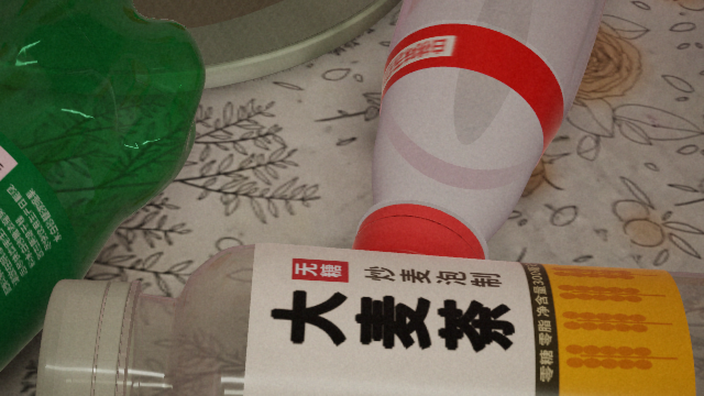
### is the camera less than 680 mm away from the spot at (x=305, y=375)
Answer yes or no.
Yes.

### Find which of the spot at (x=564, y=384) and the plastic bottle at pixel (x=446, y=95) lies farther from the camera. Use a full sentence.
Comparing the plastic bottle at pixel (x=446, y=95) and the spot at (x=564, y=384), the more distant object is the plastic bottle at pixel (x=446, y=95).

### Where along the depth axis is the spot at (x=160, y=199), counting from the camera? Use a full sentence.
Relative to the camera, the spot at (x=160, y=199) sits at a depth of 386 mm.

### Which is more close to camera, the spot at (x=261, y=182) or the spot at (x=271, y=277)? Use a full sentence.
In the depth comparison of the spot at (x=261, y=182) and the spot at (x=271, y=277), the closer one is the spot at (x=271, y=277).

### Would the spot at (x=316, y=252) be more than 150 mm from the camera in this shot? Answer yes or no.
Yes.

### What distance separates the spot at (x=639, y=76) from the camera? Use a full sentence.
The spot at (x=639, y=76) is at a depth of 443 mm.

